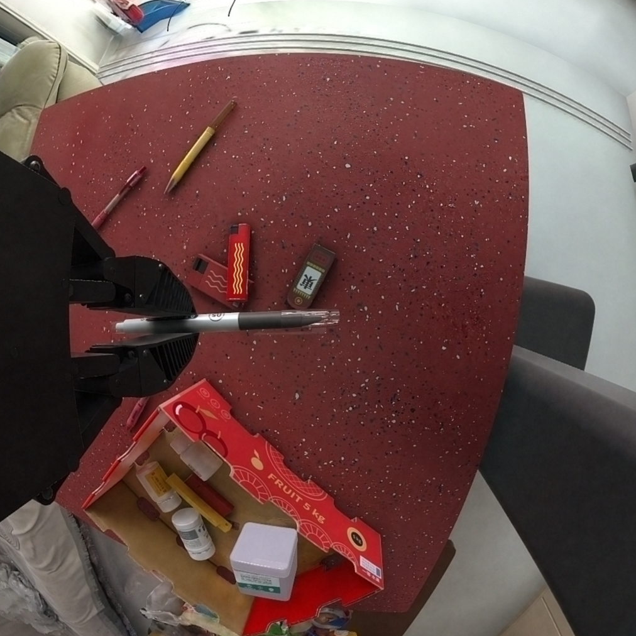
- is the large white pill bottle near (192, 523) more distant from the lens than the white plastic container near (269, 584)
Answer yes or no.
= Yes
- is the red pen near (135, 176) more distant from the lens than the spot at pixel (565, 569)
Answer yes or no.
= Yes
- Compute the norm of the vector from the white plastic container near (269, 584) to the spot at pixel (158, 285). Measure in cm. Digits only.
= 36
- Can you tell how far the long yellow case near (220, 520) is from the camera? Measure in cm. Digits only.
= 33
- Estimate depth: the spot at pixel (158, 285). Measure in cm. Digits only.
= 13
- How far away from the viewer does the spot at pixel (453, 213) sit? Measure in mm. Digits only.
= 286
